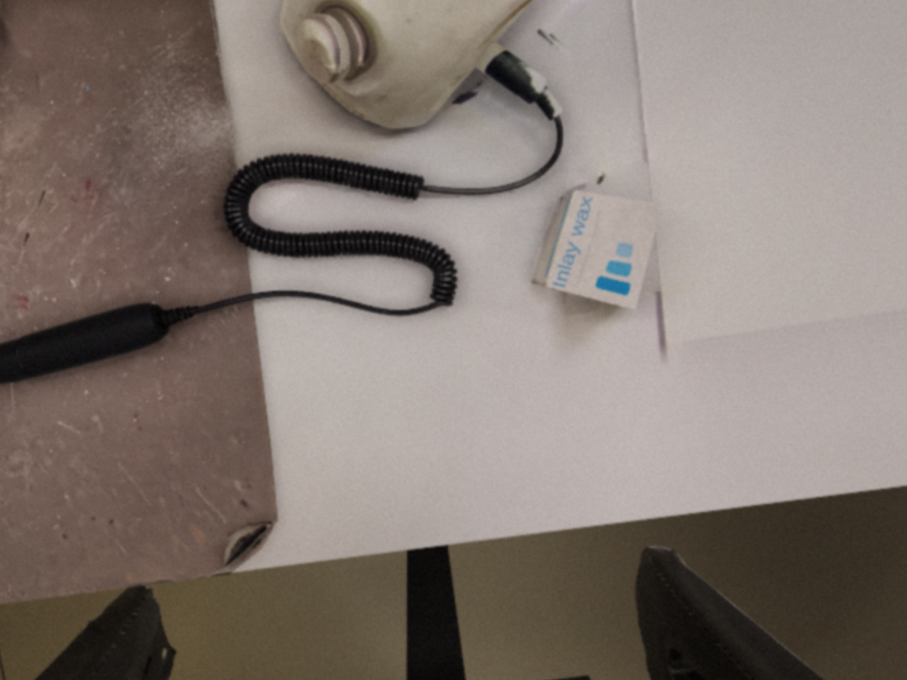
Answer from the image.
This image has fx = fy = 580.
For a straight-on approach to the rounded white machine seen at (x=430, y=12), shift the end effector 1 inch right and 3 inches up.
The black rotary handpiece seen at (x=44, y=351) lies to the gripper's left.
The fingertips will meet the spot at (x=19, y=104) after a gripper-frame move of 9 inches left, 1 inch up and 12 inches forward.
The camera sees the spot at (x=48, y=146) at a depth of 14 inches.
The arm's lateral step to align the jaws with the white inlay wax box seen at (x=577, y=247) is 4 inches right.
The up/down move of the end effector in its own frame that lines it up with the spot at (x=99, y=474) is 7 inches down.
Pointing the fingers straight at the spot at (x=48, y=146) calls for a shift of 8 inches left and 0 inches up.
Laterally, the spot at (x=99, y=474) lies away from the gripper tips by 7 inches left.
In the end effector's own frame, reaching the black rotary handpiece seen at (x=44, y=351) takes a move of 8 inches left, 4 inches down and 9 inches forward.
